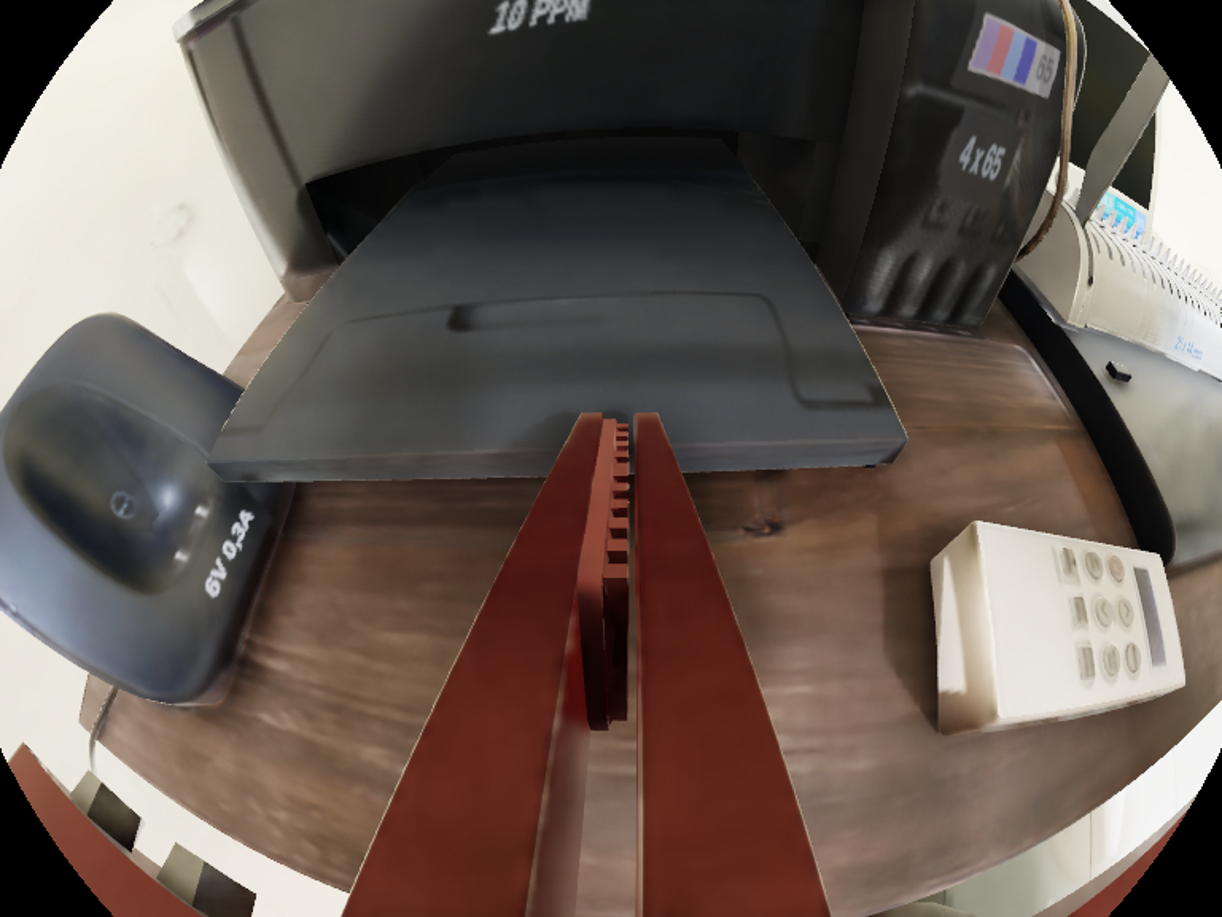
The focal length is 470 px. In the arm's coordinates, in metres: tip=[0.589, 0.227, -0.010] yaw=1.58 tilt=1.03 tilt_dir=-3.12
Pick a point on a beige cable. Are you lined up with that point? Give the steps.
Beige cable: at (1060, 196)
Going straight down, the gripper lands at: (625, 578)
Error right in the image ≈ 0.171 m
Error up in the image ≈ 0.098 m
Image right, in the arm's axes = (cos(yaw), sin(yaw)) = (cos(1.58), sin(1.58)) = (-0.009, 1.000)
Image up, in the arm's axes = (-sin(yaw), cos(yaw)) = (-1.000, -0.009)
Move = error right × image right + error up × image up = 0.171 × (-0.009, 1.000) + 0.098 × (-1.000, -0.009) = (-0.100, 0.170) m
Target = tip + move = (0.589, 0.227) + (-0.100, 0.170) = (0.489, 0.397) m
Length of the move = √((-0.100)² + 0.170²) = 0.197 m
Lined up (within 0.02 m)? 0.197 ≥ 0.02, so no
